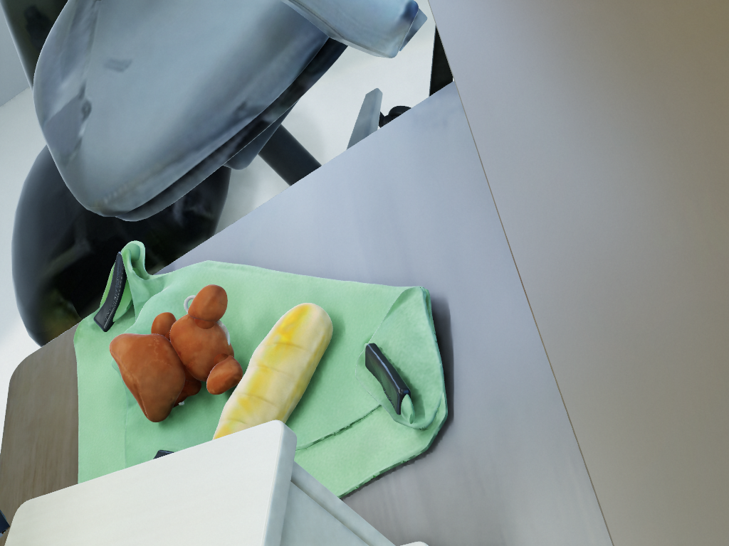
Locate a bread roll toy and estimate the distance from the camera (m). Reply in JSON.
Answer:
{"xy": [278, 362], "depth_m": 0.656}

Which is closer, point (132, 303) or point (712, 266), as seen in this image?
point (712, 266)

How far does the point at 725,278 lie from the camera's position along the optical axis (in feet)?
1.258

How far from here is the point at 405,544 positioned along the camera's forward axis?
55.2cm

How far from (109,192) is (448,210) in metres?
0.786

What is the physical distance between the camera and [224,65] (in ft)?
4.590

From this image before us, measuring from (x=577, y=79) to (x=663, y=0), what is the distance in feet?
0.146

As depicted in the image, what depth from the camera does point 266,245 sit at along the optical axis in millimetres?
779

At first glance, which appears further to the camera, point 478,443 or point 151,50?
point 151,50

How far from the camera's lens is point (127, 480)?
20.63 inches

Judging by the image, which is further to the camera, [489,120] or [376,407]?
[376,407]

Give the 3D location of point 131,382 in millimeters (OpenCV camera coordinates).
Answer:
(-128, 60, 698)

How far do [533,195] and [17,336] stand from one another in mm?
2154

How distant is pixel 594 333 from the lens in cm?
40.0

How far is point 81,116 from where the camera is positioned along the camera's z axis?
1.533 m

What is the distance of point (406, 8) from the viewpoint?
132.8 cm

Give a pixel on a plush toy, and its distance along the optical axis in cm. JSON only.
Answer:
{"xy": [190, 345], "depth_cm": 70.0}

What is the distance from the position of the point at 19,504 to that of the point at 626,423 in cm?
49.5

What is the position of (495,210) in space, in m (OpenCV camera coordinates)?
(0.069, -0.033, 0.672)
